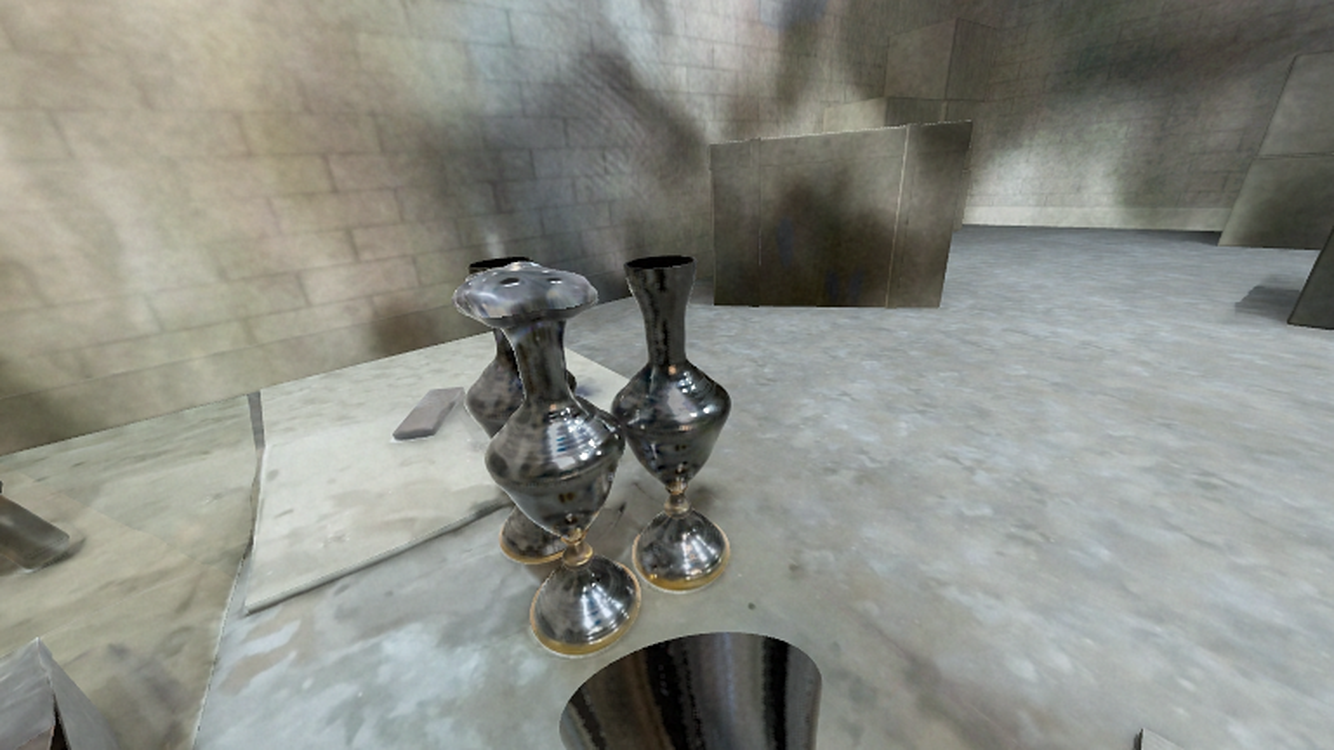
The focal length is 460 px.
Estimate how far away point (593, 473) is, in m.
0.335
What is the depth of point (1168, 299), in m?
1.191
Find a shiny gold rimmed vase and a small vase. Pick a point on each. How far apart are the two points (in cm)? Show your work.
Shiny gold rimmed vase: at (558, 440), depth ~ 33.4 cm
Small vase: at (695, 412), depth ~ 38.3 cm
Difference across the image ~ 10.4 cm
Depth difference = 38.3 - 33.4 = 4.9 cm
Total distance = sqrt(difference across the image**2 + depth difference**2) = sqrt(10.4**2 + 4.9**2) = 11.5 cm
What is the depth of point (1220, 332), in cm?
96.9
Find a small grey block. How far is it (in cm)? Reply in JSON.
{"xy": [442, 408], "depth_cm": 81.1}
